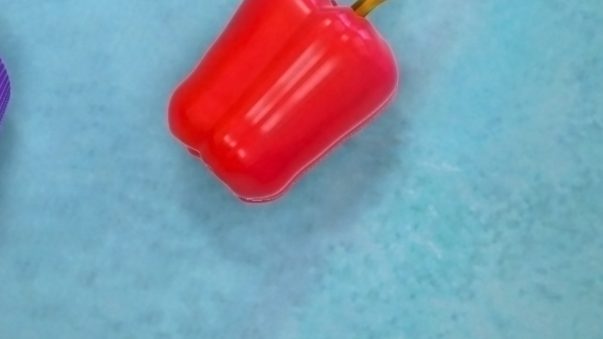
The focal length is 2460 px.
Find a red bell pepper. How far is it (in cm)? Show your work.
Location: (246, 94)
Opposite edges: (238, 6), (366, 125)
Span in pixels = sqrt((366 - 238)**2 + (125 - 6)**2) = 175 px
Real span ~ 4.6 cm
Distance from the camera = focal length * real span / span in pixels = 2460 * 4.6 / 175 = 64.7 cm
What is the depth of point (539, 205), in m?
0.675
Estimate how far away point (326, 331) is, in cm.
66.6
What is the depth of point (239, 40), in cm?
64.5
